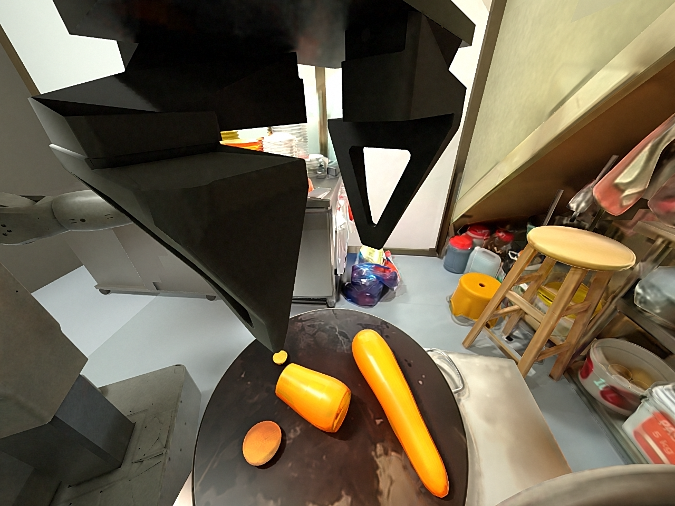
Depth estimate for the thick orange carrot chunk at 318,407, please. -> 278 mm
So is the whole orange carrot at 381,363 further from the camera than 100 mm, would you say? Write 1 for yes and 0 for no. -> 1
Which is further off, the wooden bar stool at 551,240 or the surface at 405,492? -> The wooden bar stool at 551,240
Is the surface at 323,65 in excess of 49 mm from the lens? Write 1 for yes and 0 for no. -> 1
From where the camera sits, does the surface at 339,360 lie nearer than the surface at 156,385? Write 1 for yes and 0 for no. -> 1
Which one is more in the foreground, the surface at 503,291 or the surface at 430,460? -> The surface at 430,460
